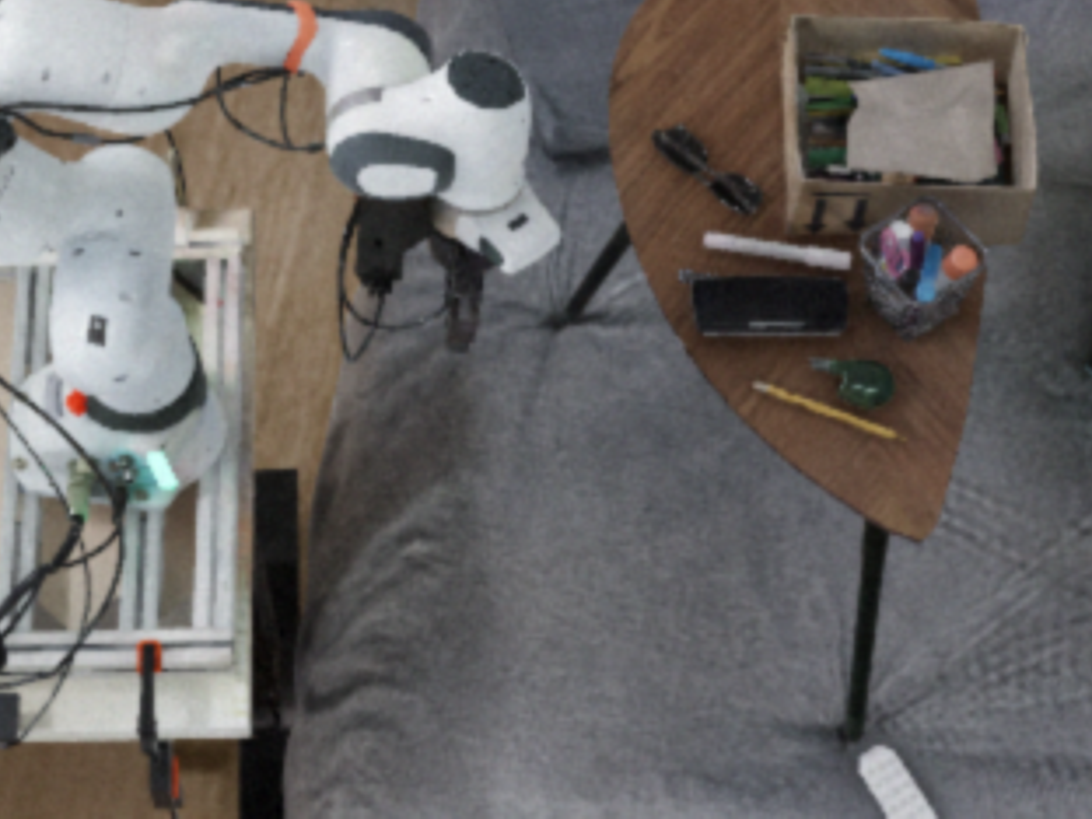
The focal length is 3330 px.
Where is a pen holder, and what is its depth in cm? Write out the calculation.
Location: (939, 313)
Opposite edges: (872, 306), (963, 224)
Size in the image = √((963 - 872)² + (306 - 224)²) = 122 px
Real size ≈ 12.5 cm
Distance from the camera = focal length · real size / size in the image = 3330 · 12.5 / 122 = 341.2 cm
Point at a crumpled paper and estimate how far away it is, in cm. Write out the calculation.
Location: (897, 127)
Opposite edges: (847, 125), (993, 120)
Size in the image = √((993 - 847)² + (125 - 120)²) = 146 px
Real size ≈ 14.5 cm
Distance from the camera = focal length · real size / size in the image = 3330 · 14.5 / 146 = 330.7 cm
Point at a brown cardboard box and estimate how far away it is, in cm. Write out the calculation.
Location: (992, 225)
Opposite edges: (784, 126), (1035, 133)
Size in the image = √((1035 - 784)² + (133 - 126)²) = 251 px
Real size ≈ 25.0 cm
Distance from the camera = focal length · real size / size in the image = 3330 · 25.0 / 251 = 331.7 cm
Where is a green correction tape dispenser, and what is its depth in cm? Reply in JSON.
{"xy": [862, 376], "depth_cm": 325.3}
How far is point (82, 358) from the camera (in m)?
3.08
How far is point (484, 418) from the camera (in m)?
3.81
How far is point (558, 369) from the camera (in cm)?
382.8
